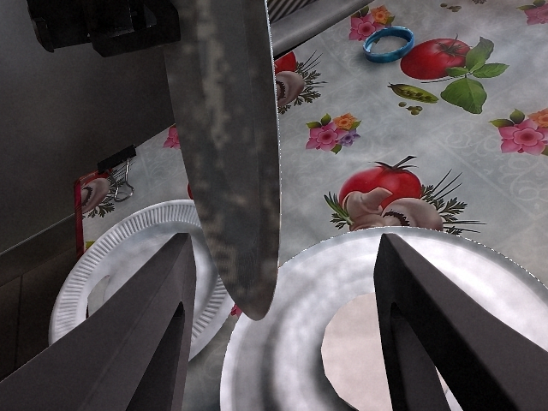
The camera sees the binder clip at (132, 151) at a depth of 53 centimetres.
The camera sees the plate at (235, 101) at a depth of 15 centimetres.
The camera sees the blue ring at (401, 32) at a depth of 50 centimetres.
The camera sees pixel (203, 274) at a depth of 36 centimetres.
